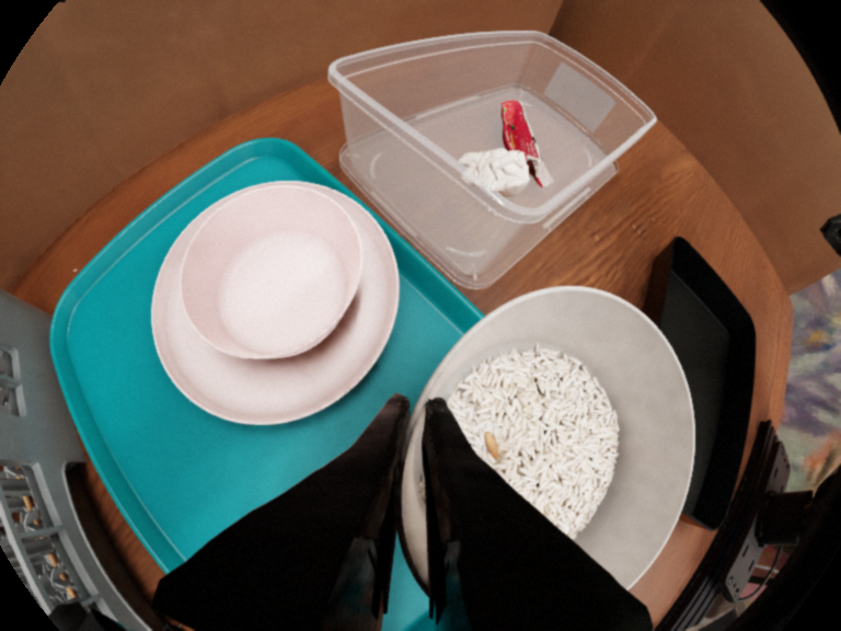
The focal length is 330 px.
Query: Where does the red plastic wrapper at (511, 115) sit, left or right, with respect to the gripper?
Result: Right
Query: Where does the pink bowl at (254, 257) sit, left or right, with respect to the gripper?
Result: Left
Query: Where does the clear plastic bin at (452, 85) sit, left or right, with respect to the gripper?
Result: Right
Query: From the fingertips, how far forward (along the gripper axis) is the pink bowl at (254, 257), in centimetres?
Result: Around 14.4 centimetres
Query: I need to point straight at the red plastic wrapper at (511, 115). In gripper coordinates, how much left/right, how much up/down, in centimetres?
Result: Right by 9.2 centimetres; up by 12.7 centimetres
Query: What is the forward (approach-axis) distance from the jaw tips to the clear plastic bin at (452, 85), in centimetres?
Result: Around 28.8 centimetres
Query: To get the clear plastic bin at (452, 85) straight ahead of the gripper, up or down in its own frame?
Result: Up
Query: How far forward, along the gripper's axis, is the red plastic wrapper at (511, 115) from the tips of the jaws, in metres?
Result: Around 0.309 metres
